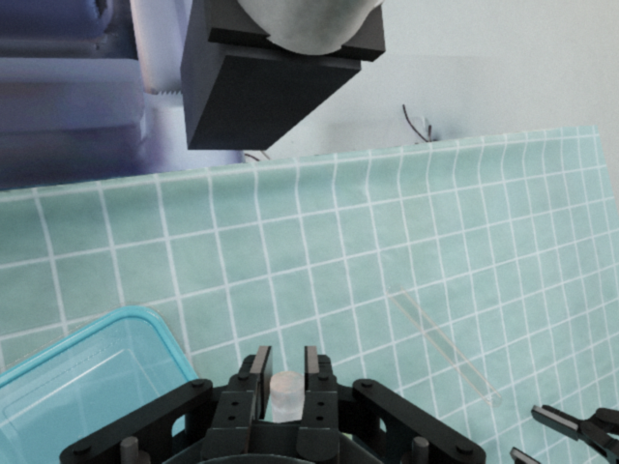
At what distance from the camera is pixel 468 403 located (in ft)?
1.371

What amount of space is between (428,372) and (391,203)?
7.32 inches

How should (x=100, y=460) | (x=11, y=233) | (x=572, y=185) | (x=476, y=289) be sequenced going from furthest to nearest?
1. (x=572, y=185)
2. (x=476, y=289)
3. (x=11, y=233)
4. (x=100, y=460)

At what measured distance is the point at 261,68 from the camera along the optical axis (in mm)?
356

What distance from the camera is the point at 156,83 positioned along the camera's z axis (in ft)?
2.069

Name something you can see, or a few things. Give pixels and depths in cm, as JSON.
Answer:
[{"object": "clear glass tube", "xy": [399, 293], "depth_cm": 36.1}]

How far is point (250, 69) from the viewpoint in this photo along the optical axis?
0.356m

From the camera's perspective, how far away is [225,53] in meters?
0.325

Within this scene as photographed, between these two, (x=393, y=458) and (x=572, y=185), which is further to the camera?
(x=572, y=185)

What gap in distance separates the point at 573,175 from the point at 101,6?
607mm

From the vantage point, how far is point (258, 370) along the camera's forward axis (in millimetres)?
170

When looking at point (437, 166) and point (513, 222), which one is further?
point (513, 222)

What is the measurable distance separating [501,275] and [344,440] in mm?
394

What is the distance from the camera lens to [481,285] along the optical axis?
43.2 cm

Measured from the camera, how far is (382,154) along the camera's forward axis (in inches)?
14.52

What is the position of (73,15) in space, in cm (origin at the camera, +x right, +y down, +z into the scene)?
(-22.9, -21.0, 35.6)

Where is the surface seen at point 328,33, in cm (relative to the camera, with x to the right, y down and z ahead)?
(1.6, -17.2, 31.9)

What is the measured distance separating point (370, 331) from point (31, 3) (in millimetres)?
437
